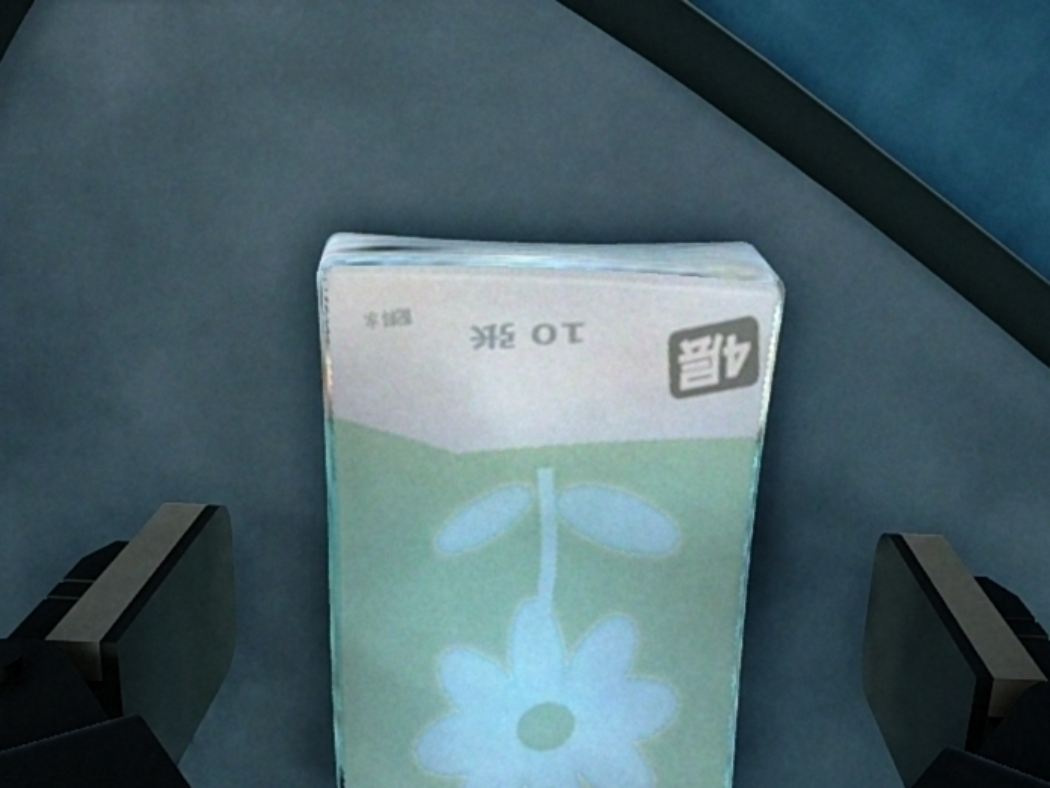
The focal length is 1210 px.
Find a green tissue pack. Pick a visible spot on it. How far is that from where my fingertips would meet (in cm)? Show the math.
Where the fingertips would meet: pixel (552, 577), depth ≈ 15.3 cm
Green tissue pack: pixel (564, 627), depth ≈ 15.0 cm
Ahead = object depth - fingertip depth = 15.0 - 15.3 = -0.3 cm
Right of the fingertips ≈ 0.2 cm
Down from the fingertips ≈ 0.6 cm
Total distance = √(ahead² + right² + down²) = √((-0.3)² + 0.2² + 0.6²) = 0.7 cm
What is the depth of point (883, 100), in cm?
15.5
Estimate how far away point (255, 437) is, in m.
0.163
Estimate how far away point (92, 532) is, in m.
0.167
